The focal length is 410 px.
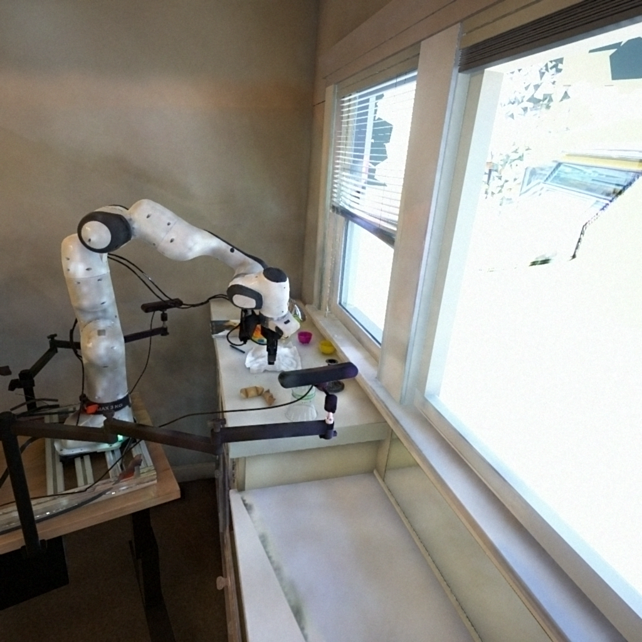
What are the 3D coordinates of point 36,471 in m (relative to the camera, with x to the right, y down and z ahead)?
(-0.827, 0.437, 1.197)

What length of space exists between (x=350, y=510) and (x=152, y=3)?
1.98 meters

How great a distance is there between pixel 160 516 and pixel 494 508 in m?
1.88

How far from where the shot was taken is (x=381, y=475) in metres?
1.24

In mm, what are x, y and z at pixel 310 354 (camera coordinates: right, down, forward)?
(-42, 127, 1561)

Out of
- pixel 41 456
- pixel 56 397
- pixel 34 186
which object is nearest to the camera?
pixel 41 456

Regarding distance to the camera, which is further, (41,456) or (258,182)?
(258,182)

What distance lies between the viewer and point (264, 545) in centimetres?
100.6

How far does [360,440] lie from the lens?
3.862 ft

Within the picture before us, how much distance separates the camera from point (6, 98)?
1.58 meters

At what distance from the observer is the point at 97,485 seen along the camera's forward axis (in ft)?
3.67

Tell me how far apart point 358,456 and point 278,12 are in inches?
71.53

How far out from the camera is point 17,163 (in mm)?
1661

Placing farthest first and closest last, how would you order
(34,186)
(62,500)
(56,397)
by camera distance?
(56,397) > (34,186) > (62,500)

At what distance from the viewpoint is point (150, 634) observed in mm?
1489

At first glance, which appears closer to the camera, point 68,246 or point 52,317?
point 68,246

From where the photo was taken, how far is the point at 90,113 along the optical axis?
5.496 ft

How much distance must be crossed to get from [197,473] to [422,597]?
1755 millimetres

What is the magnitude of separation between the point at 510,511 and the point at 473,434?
179 millimetres

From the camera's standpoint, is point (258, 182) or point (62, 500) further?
point (258, 182)

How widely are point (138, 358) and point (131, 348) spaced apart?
2.35 inches

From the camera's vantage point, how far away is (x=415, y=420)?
1060 mm

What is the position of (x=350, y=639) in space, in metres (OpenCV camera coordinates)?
(0.058, 0.634, 0.818)
